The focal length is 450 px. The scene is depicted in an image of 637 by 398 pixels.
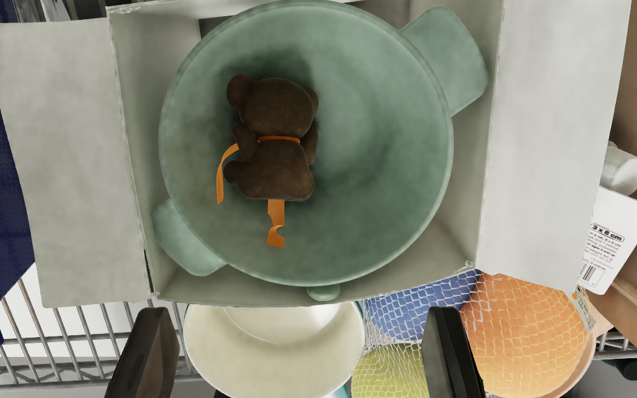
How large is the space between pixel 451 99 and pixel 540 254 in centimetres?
6.9

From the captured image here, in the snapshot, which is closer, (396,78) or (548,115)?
(548,115)

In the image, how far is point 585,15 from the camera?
141 millimetres

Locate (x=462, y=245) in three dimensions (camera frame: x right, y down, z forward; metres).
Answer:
(0.068, 0.022, 0.210)

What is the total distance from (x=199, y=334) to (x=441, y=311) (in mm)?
255

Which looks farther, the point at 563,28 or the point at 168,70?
the point at 168,70

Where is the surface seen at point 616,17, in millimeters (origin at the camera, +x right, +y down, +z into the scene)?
(89, -54, 134)

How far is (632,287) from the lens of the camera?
232 mm

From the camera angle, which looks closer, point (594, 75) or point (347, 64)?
point (594, 75)

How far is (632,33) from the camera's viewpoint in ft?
0.631

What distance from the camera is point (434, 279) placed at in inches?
7.87

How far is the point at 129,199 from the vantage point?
0.597 feet

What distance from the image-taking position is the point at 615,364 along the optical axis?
3.294 ft

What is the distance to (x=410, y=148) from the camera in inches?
8.46

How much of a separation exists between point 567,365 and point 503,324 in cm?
3.8

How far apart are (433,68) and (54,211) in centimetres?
15.7

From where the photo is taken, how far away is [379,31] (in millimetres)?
177
